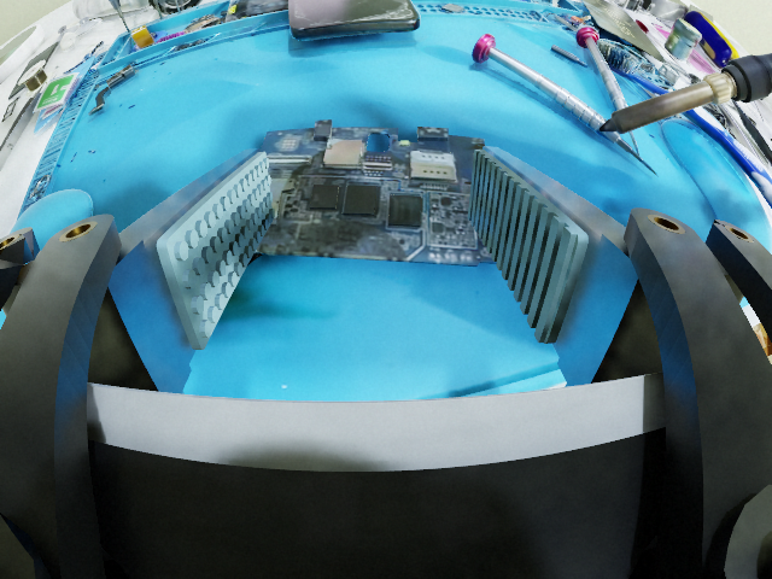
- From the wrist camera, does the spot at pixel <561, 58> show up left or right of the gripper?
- The answer is right.
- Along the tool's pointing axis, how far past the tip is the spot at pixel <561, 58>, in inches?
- Looks like 5.0 inches.
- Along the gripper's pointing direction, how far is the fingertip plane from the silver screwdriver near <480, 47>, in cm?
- I'd say 9.1 centimeters.
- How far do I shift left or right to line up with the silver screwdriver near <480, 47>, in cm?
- 5.7 centimeters to the right, approximately.
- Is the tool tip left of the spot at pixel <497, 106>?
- yes
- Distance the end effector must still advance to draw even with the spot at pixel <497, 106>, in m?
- Around 0.072 meters forward.
